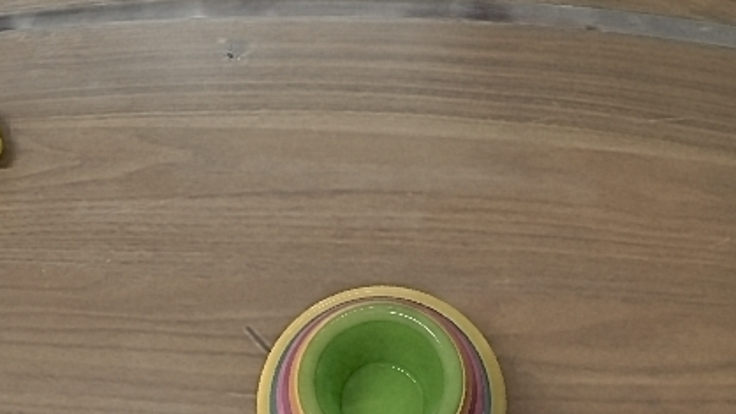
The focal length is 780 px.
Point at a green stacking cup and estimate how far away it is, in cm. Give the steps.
Location: (391, 404)
Edges: (297, 382), (462, 382)
Span in the image = 462 − 297 = 165 px
True span ≈ 5.1 cm
Distance from the camera = focal length × true span ÷ span in the image = 780 × 5.1 ÷ 165 = 24.1 cm
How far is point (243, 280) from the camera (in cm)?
33.5
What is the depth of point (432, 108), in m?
0.370
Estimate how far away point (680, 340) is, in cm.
32.7
